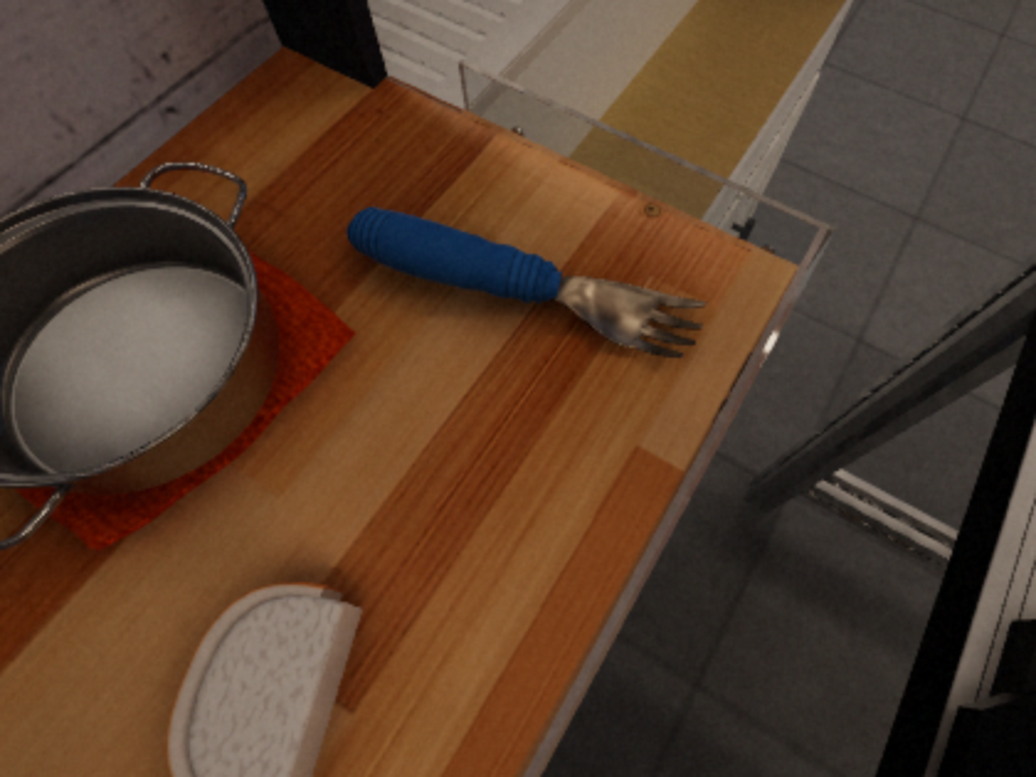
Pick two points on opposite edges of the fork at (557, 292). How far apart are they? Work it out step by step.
Real size ≈ 13.0 cm
Edge pixels: (347, 230), (675, 327)
Size in the image = √((675 - 347)² + (327 - 230)²) = 342 px
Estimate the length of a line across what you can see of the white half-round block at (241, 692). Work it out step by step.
Real size ≈ 4.0 cm
Edge pixels: (185, 675), (330, 719)
Size in the image = √((330 - 185)² + (719 - 675)²) = 152 px
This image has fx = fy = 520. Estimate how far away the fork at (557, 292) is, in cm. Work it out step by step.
Depth = focal length · real size / size in the image = 520 · 13.0 / 342 = 19.8 cm
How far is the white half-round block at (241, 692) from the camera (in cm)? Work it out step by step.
Depth = focal length · real size / size in the image = 520 · 4.0 / 152 = 13.7 cm
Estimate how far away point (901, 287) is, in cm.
88.9
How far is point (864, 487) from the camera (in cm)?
61.5
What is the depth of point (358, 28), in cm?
22.0
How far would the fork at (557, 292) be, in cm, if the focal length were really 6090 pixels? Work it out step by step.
Depth = focal length · real size / size in the image = 6090 · 13.0 / 342 = 231.5 cm
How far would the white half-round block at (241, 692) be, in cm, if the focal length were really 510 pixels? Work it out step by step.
Depth = focal length · real size / size in the image = 510 · 4.0 / 152 = 13.4 cm
